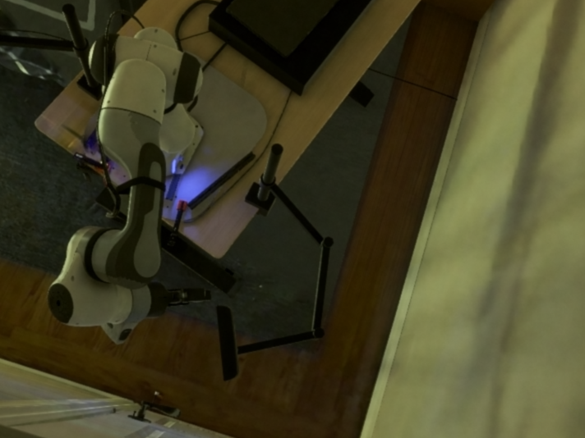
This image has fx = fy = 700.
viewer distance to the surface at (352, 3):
2.19 m.
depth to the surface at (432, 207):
3.03 m.
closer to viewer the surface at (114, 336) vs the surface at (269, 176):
The surface at (114, 336).
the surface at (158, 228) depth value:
1.25 m.
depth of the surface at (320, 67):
2.17 m.
